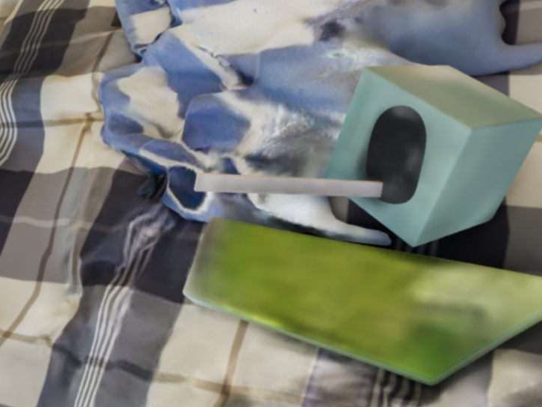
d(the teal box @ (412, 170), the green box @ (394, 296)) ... 114 millimetres
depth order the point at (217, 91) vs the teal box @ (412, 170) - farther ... the point at (217, 91)
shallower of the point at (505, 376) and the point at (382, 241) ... the point at (505, 376)
